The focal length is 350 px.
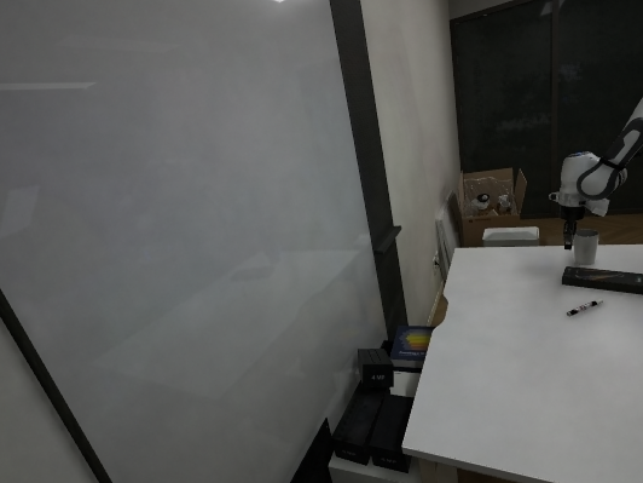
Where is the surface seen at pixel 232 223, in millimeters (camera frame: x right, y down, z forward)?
(-197, -40, 784)

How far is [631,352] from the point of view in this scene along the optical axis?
3.102ft

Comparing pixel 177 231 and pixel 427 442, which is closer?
pixel 177 231

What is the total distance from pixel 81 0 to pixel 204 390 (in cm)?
68.1

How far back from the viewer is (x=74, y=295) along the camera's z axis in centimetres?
50.4

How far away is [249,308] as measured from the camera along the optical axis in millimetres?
824

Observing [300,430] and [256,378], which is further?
[300,430]

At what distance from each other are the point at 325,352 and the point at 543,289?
33.57 inches

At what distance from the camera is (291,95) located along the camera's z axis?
1006 millimetres

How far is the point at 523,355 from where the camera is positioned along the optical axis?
101.9cm

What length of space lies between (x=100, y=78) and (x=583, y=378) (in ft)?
4.043

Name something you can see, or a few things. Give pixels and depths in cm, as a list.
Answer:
- black box [376,362]: 117.1 cm
- white mug [586,254]: 138.7 cm

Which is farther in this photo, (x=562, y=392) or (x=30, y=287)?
(x=562, y=392)

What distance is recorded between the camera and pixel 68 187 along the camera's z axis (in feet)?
1.647

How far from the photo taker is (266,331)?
2.874ft

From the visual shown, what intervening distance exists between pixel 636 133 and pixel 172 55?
47.85 inches

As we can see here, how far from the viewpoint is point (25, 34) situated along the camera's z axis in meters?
0.466

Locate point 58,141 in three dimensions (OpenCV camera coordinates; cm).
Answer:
(-36.3, -13.8, 49.4)
